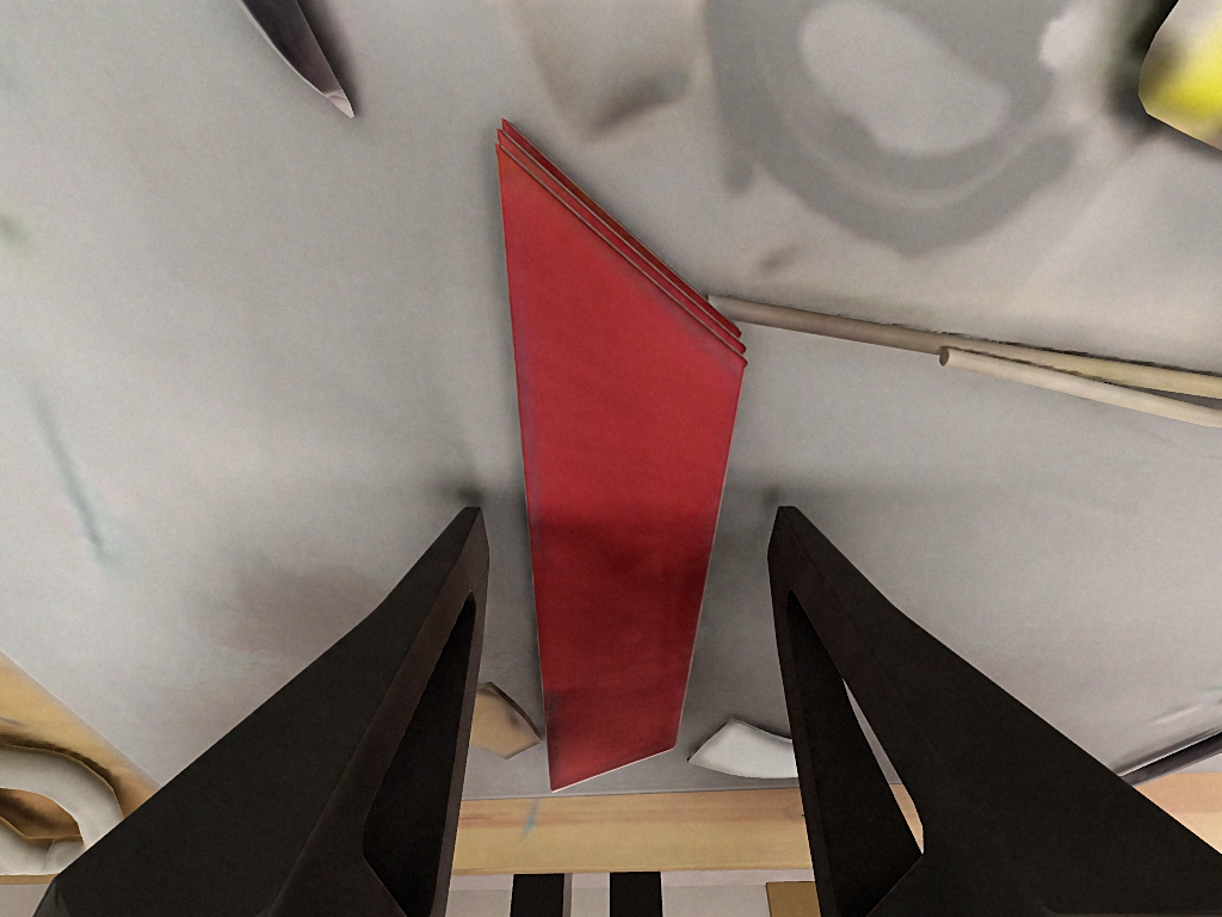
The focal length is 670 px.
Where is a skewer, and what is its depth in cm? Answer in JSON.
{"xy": [1196, 387], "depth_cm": 10.6}
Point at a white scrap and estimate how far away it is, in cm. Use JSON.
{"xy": [748, 749], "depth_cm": 19.0}
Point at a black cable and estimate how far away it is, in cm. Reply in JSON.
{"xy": [1202, 752], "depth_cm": 19.5}
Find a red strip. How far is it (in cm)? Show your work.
Pixel: (612, 459)
Edges: (522, 468), (731, 450)
Span in the image = √((731 − 522)² + (468 − 450)²) = 210 px
Physical span ≈ 3.3 cm
Distance from the camera = focal length × physical span / span in the image = 670 × 3.3 / 210 = 10.5 cm
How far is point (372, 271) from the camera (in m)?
0.099
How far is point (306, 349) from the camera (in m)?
0.107
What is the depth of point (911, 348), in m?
0.103
